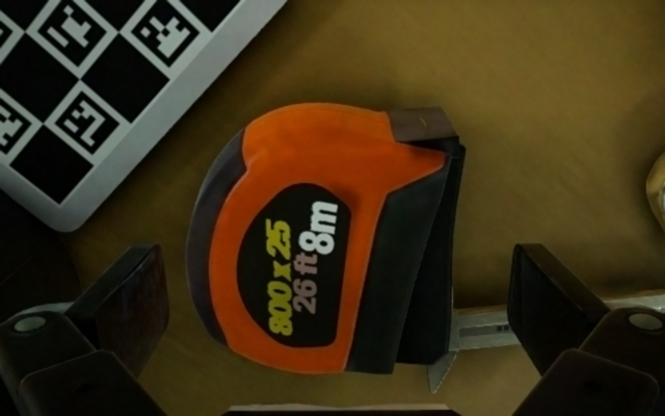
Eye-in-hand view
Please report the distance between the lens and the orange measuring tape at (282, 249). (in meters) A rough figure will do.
0.15 meters
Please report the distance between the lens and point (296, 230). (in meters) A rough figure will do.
0.14 meters
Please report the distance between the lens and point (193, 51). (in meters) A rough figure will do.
0.16 meters
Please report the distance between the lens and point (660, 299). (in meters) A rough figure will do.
0.19 meters
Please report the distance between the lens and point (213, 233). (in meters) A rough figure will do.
0.15 meters
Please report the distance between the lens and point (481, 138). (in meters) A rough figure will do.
0.18 meters
